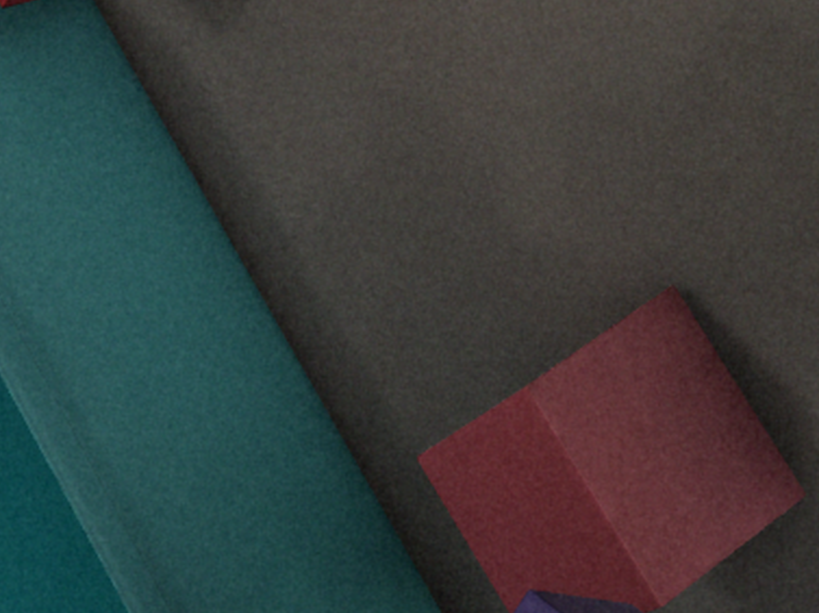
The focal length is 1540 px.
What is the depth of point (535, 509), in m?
0.39
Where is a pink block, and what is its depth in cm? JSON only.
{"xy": [659, 494], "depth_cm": 37.7}
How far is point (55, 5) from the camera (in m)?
0.56
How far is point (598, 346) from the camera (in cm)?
38.8
